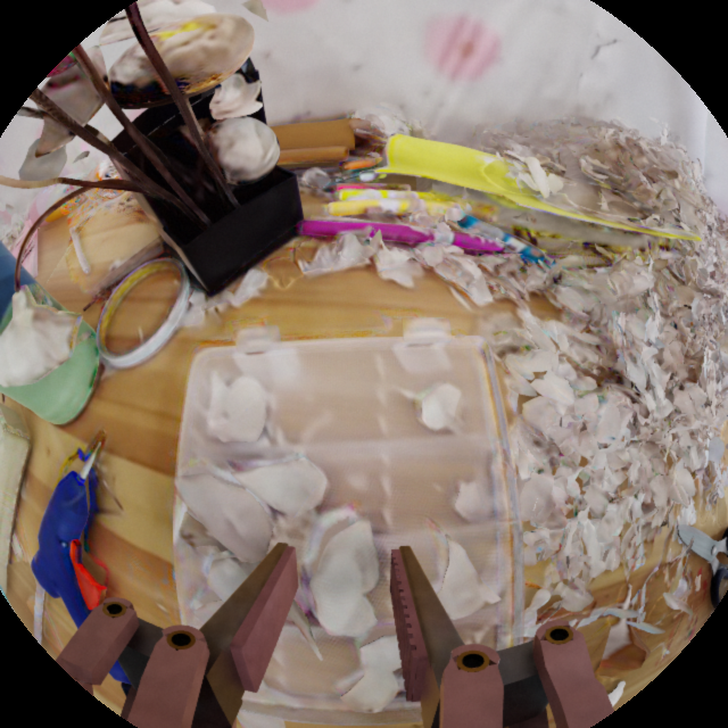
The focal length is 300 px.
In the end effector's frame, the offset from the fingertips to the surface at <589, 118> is 253 mm to the right, 351 mm up and 29 mm forward.
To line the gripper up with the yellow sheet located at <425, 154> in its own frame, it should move 58 mm to the right and 259 mm up.
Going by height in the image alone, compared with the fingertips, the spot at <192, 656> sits lower.
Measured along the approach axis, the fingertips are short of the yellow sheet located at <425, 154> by 65 mm.
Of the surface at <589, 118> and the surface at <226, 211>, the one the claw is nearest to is the surface at <226, 211>.
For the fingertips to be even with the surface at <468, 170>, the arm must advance 56 mm.
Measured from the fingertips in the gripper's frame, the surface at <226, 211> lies 82 mm to the left, 186 mm up and 44 mm forward.
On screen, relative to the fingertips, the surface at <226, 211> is higher.
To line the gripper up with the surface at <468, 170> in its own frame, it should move 87 mm to the right and 235 mm up.
